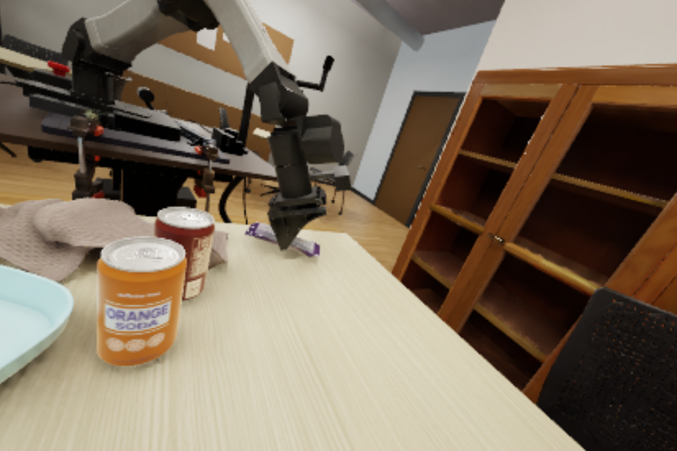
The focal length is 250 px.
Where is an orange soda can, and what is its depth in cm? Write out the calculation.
Location: (123, 318)
Endpoints: (141, 236), (141, 364)
Apparent span = 364 - 236 = 128 px
Actual span: about 11.2 cm
Depth = focal length * actual span / apparent span = 250 * 11.2 / 128 = 21.9 cm
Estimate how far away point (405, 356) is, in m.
0.351
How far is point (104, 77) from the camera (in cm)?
53.9
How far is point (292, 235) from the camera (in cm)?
47.0
